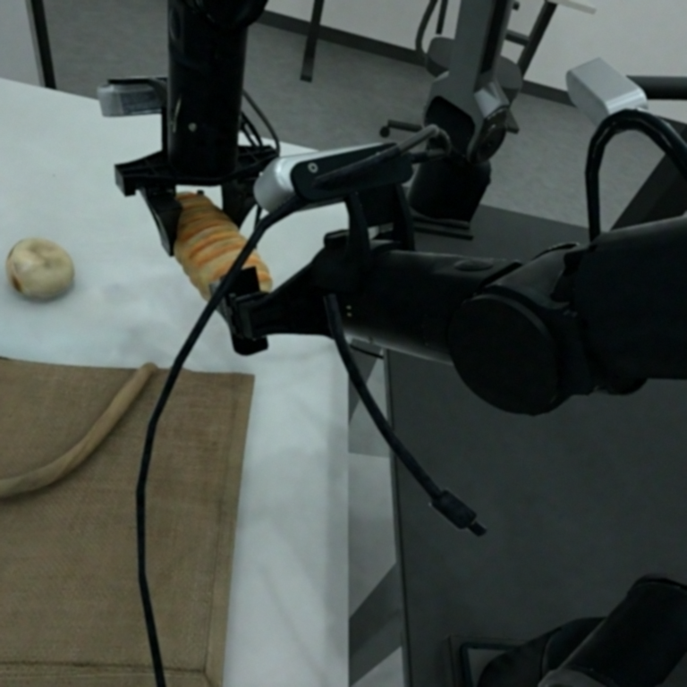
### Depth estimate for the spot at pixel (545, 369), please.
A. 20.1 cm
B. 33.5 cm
A

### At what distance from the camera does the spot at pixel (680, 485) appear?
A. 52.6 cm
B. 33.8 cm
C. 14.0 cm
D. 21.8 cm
A

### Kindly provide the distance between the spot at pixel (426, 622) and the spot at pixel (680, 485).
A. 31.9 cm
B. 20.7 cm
A

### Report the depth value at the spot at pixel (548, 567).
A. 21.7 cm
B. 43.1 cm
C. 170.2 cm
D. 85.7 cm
B

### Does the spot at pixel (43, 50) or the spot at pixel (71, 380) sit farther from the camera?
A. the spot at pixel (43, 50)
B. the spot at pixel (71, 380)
A

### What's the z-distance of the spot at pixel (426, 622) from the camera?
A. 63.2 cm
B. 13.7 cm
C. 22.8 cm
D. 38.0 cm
D

